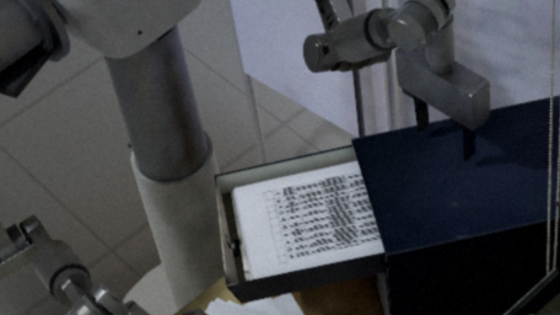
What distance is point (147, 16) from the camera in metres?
2.361

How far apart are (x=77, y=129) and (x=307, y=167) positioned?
163.6cm

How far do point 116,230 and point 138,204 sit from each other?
98 mm

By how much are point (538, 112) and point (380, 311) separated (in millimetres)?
451

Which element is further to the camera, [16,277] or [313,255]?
[16,277]

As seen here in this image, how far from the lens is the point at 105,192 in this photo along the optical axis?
3884 mm

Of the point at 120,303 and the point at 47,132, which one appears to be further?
the point at 47,132

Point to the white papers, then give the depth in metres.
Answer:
[243,252], 2.441 metres

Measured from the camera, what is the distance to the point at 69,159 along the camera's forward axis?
3982mm

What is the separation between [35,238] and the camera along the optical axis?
2463 mm

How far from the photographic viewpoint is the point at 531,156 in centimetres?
245.0

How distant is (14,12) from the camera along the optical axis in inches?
88.54

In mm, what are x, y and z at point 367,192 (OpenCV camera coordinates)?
(148, 59, 2437)

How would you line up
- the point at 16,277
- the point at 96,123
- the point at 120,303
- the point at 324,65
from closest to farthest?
the point at 120,303, the point at 324,65, the point at 16,277, the point at 96,123

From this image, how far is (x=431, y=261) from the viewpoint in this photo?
2382 millimetres

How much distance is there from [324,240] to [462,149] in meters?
0.287

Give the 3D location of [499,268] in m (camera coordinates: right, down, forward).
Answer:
(0.368, 0.187, 2.432)

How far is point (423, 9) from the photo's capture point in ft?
7.141
